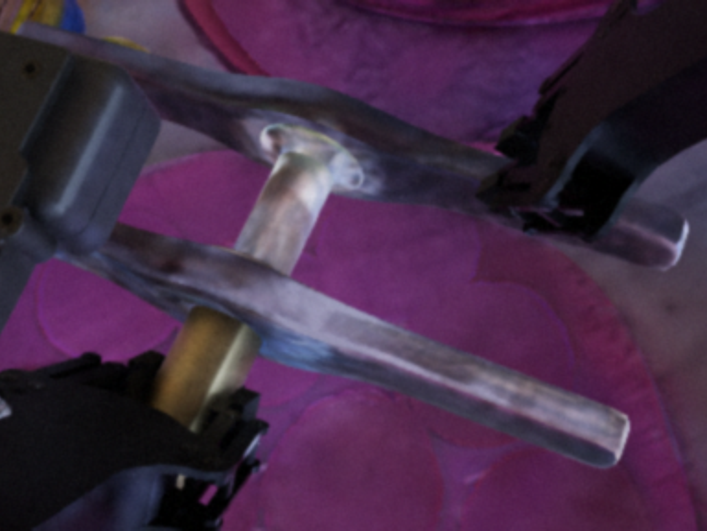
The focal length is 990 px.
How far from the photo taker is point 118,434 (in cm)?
31.2

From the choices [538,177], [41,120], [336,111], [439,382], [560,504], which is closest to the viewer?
[41,120]

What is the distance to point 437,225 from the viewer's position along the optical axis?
19.72 inches

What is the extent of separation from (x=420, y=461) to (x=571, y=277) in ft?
0.38

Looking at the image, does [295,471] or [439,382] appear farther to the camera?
[295,471]

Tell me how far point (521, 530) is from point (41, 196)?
0.939 ft

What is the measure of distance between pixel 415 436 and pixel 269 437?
0.220 feet

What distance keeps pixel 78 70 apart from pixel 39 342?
0.972ft

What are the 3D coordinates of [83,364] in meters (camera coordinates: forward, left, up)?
(0.362, 0.099, -0.036)

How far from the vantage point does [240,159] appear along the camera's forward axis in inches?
21.01

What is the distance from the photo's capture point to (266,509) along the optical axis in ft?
1.45

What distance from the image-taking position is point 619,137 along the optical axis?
30.9 centimetres

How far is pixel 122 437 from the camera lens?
31.0 cm

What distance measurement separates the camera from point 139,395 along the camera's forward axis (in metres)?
0.38

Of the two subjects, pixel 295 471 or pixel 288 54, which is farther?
pixel 288 54

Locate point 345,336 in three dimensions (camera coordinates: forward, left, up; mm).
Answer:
(367, 3, -26)

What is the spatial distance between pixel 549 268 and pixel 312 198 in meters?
0.14

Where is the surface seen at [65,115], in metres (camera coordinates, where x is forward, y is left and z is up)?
(0.219, 0.064, 0.033)

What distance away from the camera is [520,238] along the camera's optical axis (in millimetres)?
492

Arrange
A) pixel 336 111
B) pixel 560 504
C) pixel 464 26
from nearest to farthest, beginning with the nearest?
1. pixel 336 111
2. pixel 560 504
3. pixel 464 26

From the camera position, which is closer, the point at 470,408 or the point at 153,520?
the point at 153,520

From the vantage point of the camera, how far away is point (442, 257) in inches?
19.38

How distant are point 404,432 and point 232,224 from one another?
0.14 metres
